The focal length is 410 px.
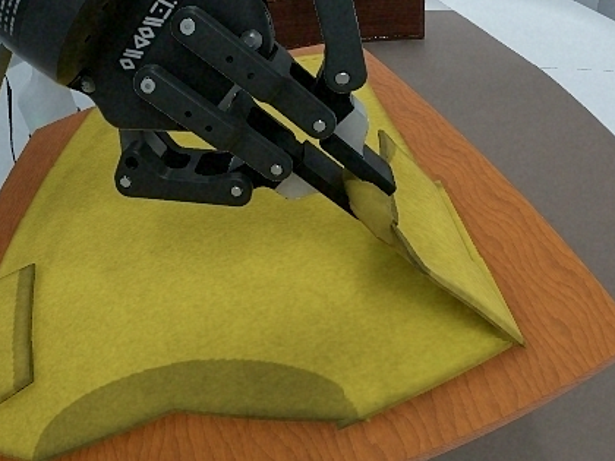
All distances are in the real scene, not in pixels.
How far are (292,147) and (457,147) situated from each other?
172mm

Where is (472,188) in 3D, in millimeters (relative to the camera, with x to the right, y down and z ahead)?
(106, -28, 246)

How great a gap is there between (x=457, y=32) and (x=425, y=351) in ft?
2.822

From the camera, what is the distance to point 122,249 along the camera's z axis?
243mm

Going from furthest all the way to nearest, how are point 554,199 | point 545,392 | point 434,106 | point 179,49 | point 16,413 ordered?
1. point 434,106
2. point 554,199
3. point 16,413
4. point 545,392
5. point 179,49

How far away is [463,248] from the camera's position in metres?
0.197

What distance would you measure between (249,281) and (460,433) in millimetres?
127

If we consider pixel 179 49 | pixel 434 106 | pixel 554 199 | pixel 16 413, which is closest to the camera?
pixel 179 49

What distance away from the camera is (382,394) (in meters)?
0.155

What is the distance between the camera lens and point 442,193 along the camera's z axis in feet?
0.779

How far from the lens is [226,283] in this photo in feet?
0.693

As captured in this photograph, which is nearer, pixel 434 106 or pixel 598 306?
pixel 598 306

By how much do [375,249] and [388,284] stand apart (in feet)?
0.079

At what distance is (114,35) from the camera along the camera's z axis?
11.9cm

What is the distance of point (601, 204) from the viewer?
36.5 cm

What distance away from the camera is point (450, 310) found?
0.587 ft

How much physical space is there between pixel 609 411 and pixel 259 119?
302 millimetres

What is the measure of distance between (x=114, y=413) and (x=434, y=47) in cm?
80.7

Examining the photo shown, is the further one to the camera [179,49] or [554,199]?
[554,199]

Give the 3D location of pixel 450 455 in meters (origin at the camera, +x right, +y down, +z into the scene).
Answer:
(0.090, 0.149, 0.225)

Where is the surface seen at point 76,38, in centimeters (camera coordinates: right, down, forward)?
(-7.0, -5.6, 9.9)

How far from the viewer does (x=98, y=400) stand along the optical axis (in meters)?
0.168

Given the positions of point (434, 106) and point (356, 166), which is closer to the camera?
point (356, 166)
